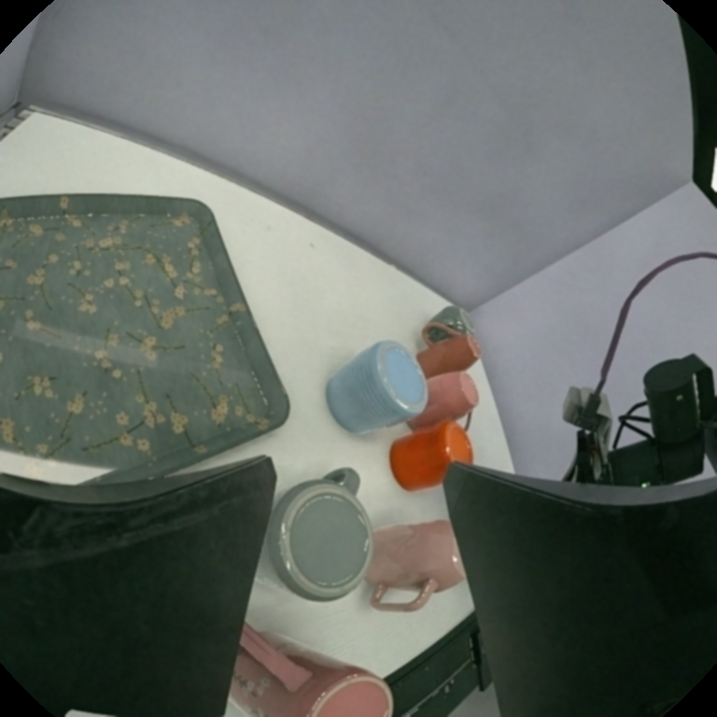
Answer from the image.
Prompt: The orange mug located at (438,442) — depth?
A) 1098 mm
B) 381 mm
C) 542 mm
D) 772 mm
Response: B) 381 mm

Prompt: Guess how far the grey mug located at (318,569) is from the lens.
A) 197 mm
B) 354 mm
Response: A) 197 mm

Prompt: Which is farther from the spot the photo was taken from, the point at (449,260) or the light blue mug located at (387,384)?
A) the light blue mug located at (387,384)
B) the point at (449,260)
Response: B) the point at (449,260)

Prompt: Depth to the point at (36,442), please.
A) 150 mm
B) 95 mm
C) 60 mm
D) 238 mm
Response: A) 150 mm

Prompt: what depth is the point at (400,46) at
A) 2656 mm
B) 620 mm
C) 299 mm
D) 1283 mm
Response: C) 299 mm

